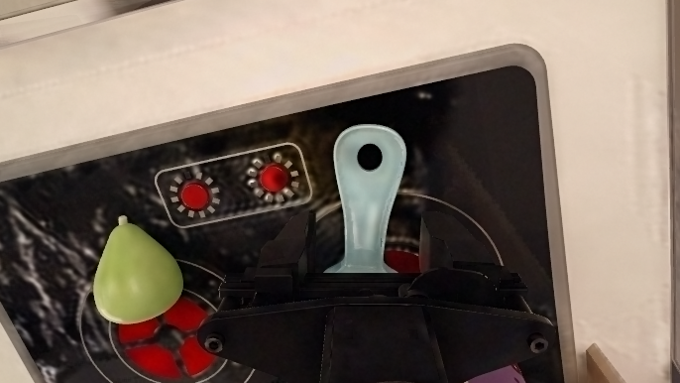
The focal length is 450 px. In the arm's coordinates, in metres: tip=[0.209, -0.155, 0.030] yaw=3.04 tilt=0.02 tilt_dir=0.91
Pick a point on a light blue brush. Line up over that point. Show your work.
Light blue brush: at (365, 198)
Going straight down, the gripper lands at: (366, 227)
Error right in the picture: about -0.001 m
Error up in the picture: about 0.012 m
Picture right, in the arm's axes = (cos(yaw), sin(yaw)) = (cos(3.04), sin(3.04)) = (-0.995, 0.101)
Picture up, in the arm's axes = (-sin(yaw), cos(yaw)) = (-0.101, -0.995)
Move = error right * picture right + error up * picture up = -0.001 * (-0.995, 0.101) + 0.012 * (-0.101, -0.995) = (0.000, -0.012) m
Goal = tip + move = (0.209, -0.155) + (0.000, -0.012) = (0.209, -0.167) m
Distance to move = sqrt(0.000^2 + (-0.012)^2) = 0.012 m
Lined up already (within 0.02 m)? 0.012 < 0.02, so yes
